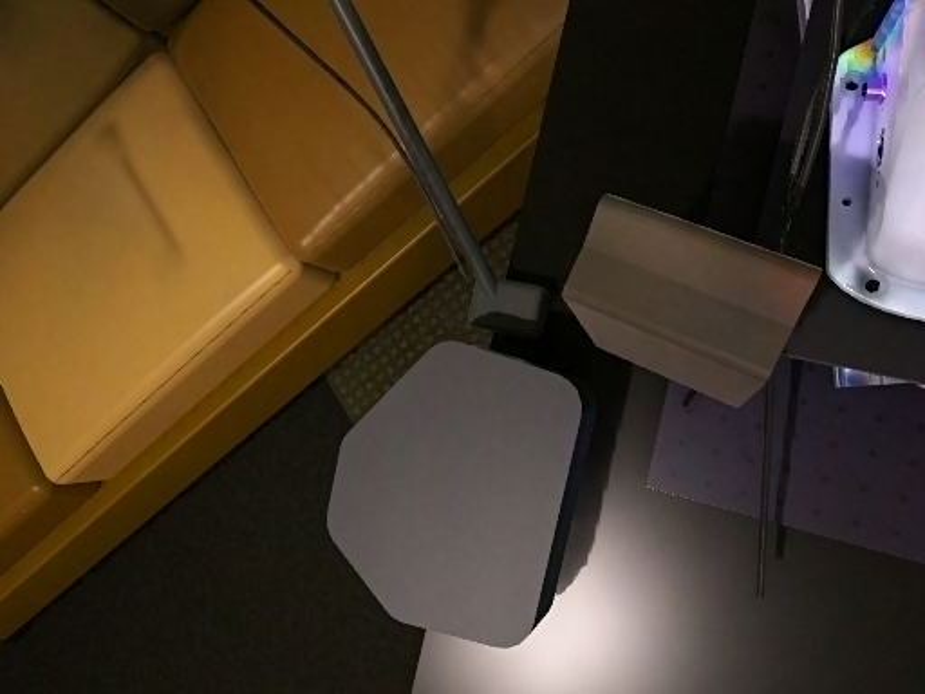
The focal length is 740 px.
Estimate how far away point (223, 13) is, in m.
1.15
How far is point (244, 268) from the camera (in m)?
1.10
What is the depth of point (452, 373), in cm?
55.1
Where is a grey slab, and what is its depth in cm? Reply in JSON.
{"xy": [450, 479], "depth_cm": 54.5}
